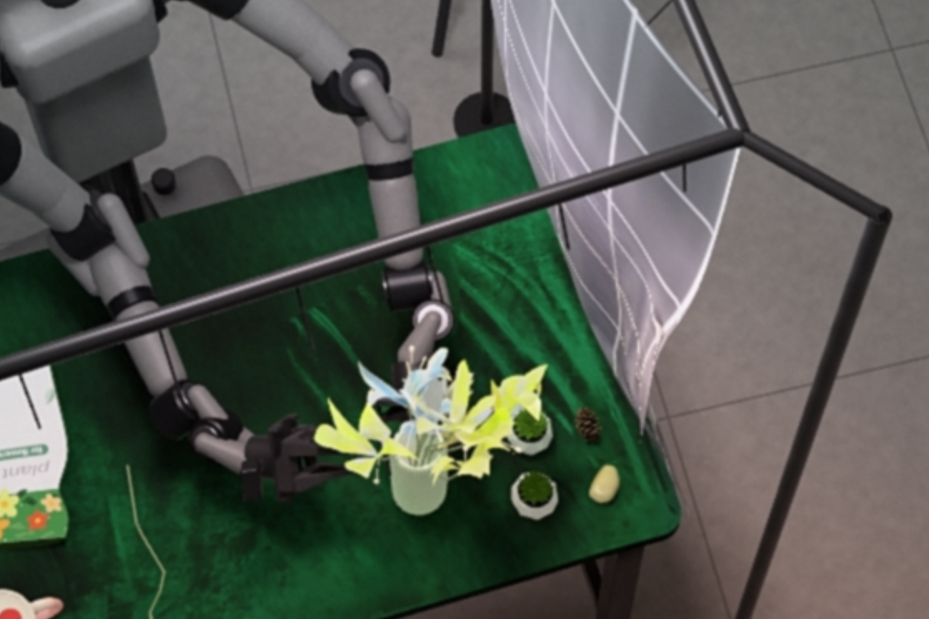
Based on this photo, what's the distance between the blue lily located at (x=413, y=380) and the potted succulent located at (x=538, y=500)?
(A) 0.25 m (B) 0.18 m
(A)
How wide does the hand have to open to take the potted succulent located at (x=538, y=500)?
0.06 m
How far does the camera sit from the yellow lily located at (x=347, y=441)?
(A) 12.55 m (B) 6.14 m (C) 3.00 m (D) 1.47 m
(C)
